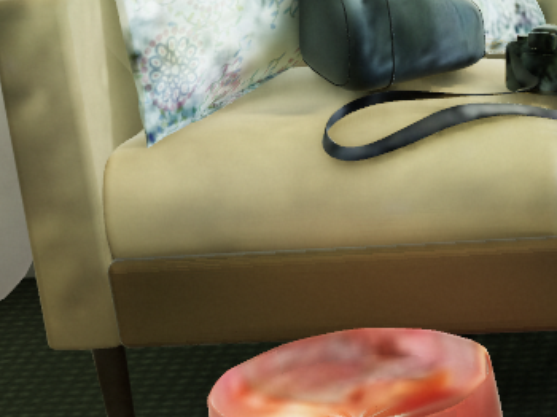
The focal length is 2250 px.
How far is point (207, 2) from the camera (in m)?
2.945
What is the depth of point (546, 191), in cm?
275.3
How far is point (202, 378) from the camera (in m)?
3.342
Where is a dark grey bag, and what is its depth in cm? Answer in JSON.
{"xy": [349, 35], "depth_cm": 286.4}
